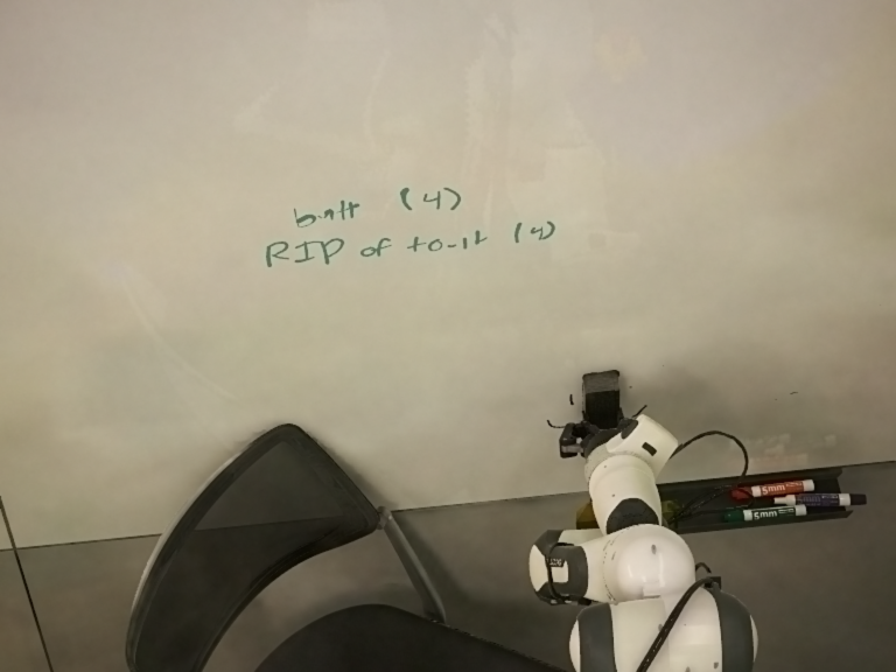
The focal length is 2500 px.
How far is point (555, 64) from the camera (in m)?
3.00
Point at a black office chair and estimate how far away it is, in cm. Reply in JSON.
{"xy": [322, 511], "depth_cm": 362.3}
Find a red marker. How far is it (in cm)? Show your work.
Position in the image: (796, 487)
Opposite edges: (752, 491), (814, 484)
Size in the image = √((814 − 752)² + (491 − 484)²) = 62 px
True size ≈ 9.3 cm
Depth = focal length × true size / size in the image = 2500 × 9.3 / 62 = 375.0 cm
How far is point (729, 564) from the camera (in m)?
3.93
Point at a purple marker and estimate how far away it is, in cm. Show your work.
Position in the image: (793, 499)
Opposite edges: (770, 499), (850, 499)
Size in the image = 850 − 770 = 80 px
True size ≈ 11.9 cm
Depth = focal length × true size / size in the image = 2500 × 11.9 / 80 = 371.9 cm
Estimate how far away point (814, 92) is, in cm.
308.7
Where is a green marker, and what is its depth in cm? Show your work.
Position in the image: (748, 515)
Opposite edges: (744, 515), (805, 509)
Size in the image = √((805 − 744)² + (515 − 509)²) = 61 px
True size ≈ 9.2 cm
Depth = focal length × true size / size in the image = 2500 × 9.2 / 61 = 377.0 cm
